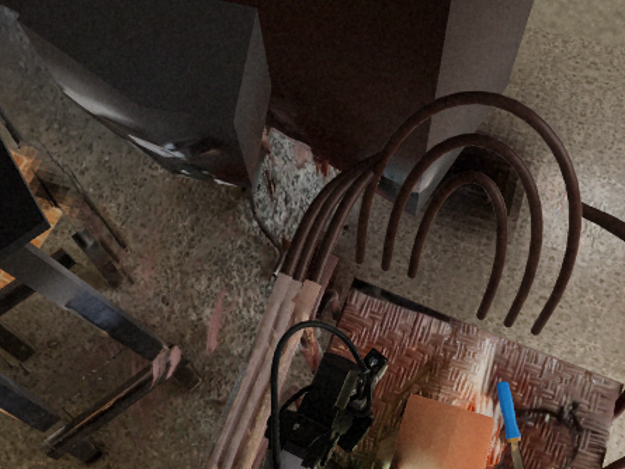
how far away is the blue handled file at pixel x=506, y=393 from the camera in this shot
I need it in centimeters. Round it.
131 cm

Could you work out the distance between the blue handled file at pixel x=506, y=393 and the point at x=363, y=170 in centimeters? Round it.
46 cm

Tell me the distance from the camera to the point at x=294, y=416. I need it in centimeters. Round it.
102 cm

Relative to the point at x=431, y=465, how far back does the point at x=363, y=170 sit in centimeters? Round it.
22 cm

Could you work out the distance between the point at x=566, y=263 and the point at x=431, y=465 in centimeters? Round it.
38 cm

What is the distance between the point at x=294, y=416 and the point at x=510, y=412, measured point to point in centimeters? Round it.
46 cm

